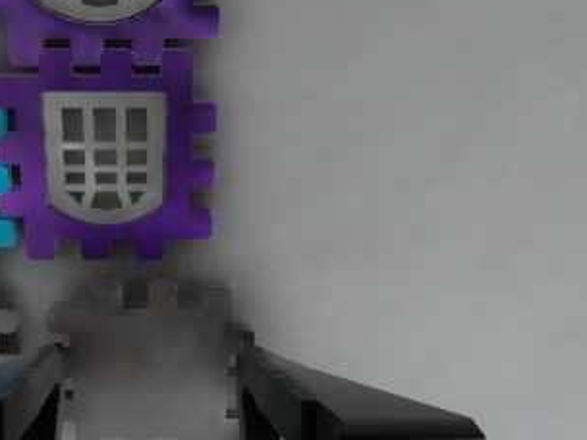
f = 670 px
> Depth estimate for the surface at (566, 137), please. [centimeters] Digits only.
18.9
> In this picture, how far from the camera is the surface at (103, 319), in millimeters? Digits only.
161
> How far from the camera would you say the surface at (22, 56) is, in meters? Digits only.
0.148
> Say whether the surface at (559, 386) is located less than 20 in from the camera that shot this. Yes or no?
Yes
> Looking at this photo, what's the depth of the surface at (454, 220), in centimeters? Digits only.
19.0
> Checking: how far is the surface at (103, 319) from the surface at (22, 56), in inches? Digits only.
2.6
